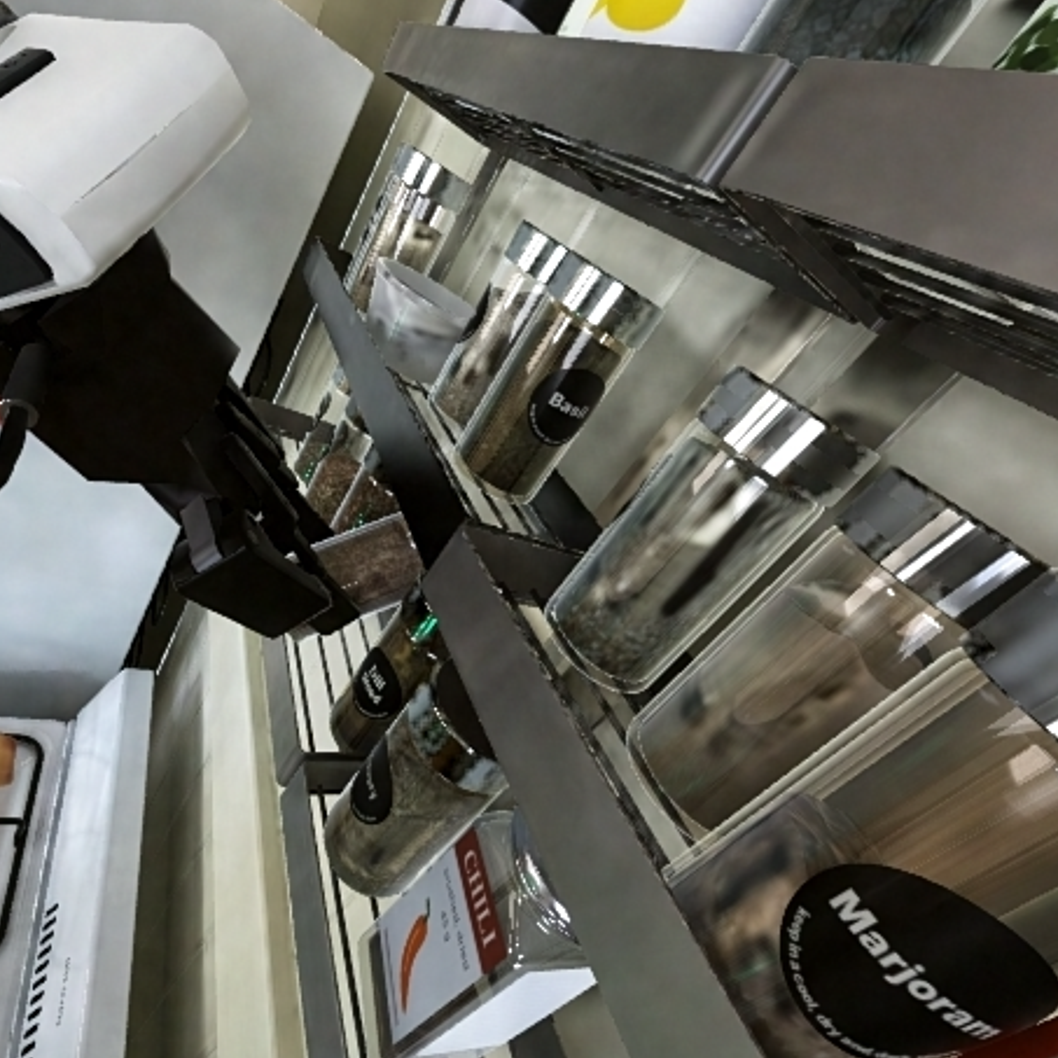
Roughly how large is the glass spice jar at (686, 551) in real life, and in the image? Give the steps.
Actual size ≈ 7.3 cm
Endpoints: (585, 674), (756, 467)
Apparent size = sqrt((756 - 585)^2 + (674 - 467)^2) = 268 px
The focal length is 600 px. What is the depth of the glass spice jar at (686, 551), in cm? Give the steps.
Distance = focal length * actual size / apparent size = 600 * 7.3 / 268 = 16.3 cm
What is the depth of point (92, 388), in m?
0.169
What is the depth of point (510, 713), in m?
0.143
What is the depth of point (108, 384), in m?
0.170
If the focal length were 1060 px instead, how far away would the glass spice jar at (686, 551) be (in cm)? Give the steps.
Distance = focal length * actual size / apparent size = 1060 * 7.3 / 268 = 28.9 cm
